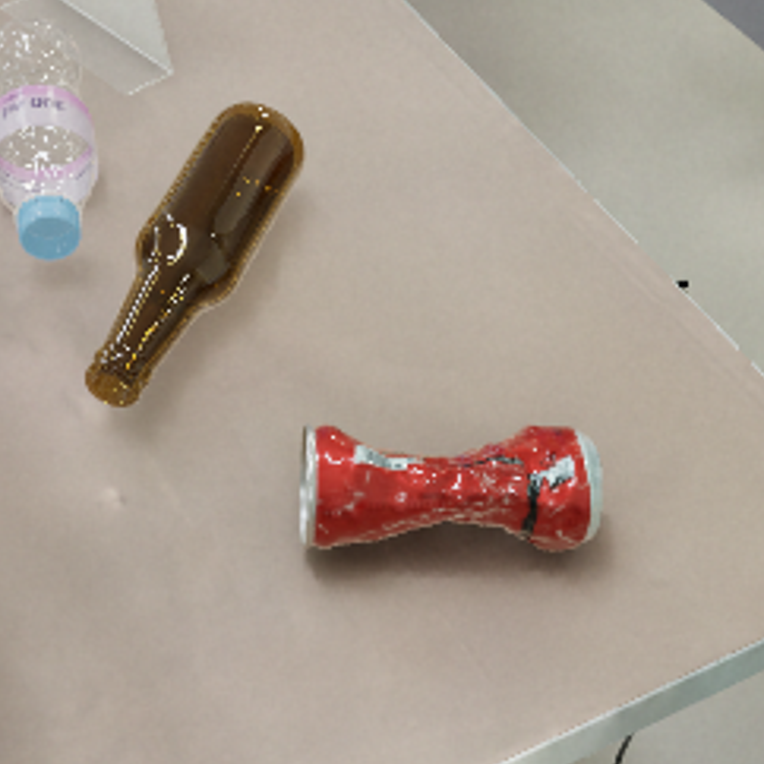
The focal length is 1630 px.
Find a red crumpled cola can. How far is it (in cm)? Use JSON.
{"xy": [557, 471], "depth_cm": 67.3}
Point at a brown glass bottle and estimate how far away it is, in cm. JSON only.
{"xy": [263, 159], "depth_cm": 81.3}
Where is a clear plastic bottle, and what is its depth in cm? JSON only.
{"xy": [36, 115], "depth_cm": 81.7}
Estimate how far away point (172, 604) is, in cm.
67.4
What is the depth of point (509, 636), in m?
0.67
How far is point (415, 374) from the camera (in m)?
0.78
